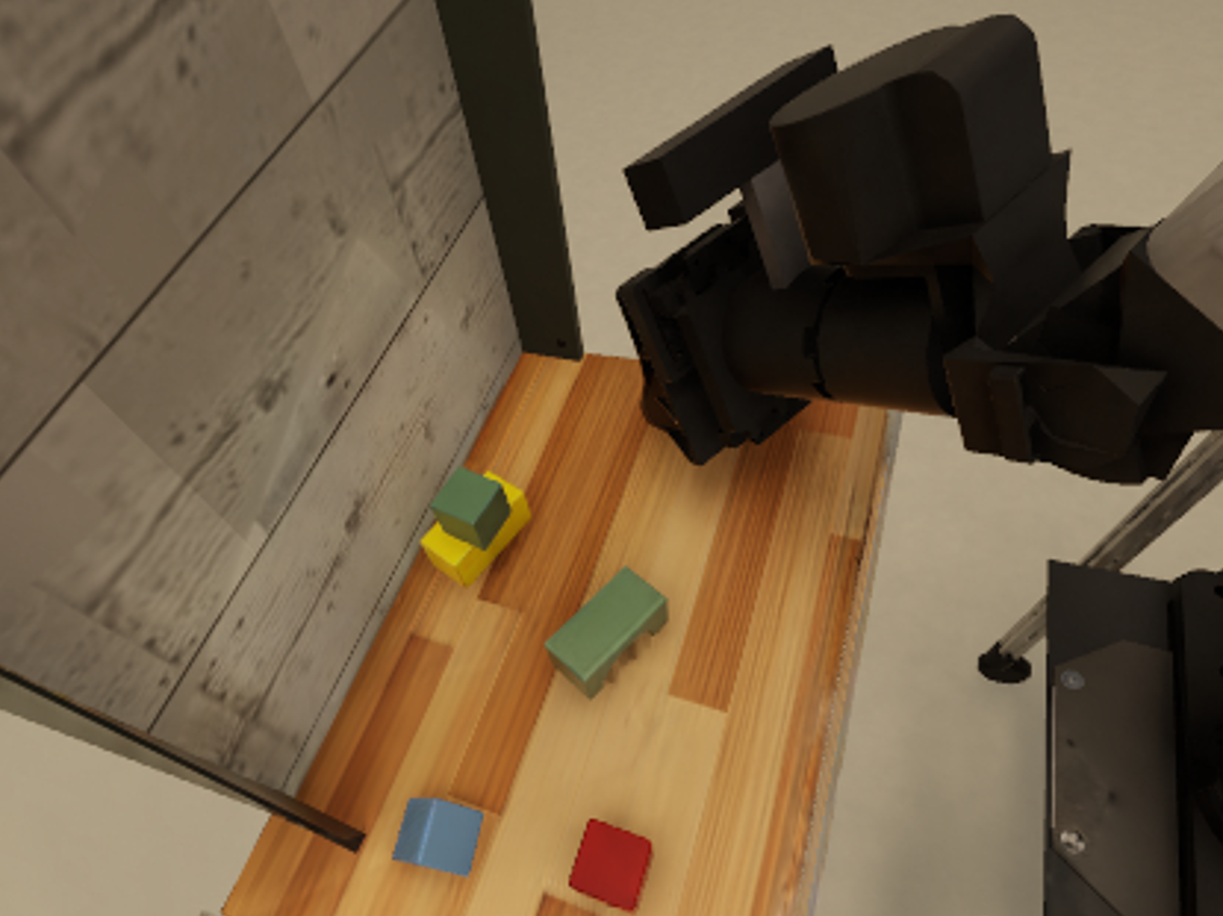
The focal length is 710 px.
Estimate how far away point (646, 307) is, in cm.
32.3
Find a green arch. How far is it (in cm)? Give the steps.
Location: (582, 637)
Edges: (563, 676), (653, 586)
Apparent size = sqrt((653 - 563)**2 + (676 - 586)**2) = 127 px
Real size ~ 6.5 cm
Distance from the camera = focal length * real size / apparent size = 710 * 6.5 / 127 = 36.3 cm
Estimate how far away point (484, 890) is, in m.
0.330
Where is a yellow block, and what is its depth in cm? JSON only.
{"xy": [461, 561], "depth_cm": 39.2}
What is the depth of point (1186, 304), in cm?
16.4
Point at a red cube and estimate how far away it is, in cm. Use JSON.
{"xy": [623, 873], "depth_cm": 29.8}
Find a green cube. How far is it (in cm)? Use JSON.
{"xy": [472, 519], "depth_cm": 36.7}
